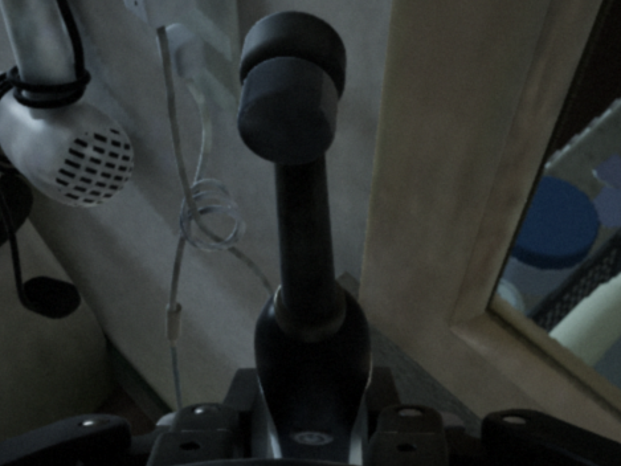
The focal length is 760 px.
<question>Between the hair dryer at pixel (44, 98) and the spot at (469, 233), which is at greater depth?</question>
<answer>hair dryer at pixel (44, 98)</answer>
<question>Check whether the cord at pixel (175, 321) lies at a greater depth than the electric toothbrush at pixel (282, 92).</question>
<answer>Yes.</answer>
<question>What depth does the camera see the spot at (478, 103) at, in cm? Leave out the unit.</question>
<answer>25.4</answer>
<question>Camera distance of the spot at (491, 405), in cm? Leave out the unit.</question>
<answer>37.2</answer>
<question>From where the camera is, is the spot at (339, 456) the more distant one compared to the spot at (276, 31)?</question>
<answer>Yes.</answer>
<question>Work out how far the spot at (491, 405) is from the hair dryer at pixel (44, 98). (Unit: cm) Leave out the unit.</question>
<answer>38.4</answer>
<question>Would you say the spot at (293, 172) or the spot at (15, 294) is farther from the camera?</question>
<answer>spot at (15, 294)</answer>
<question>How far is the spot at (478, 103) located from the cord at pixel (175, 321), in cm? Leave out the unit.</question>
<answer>34.0</answer>
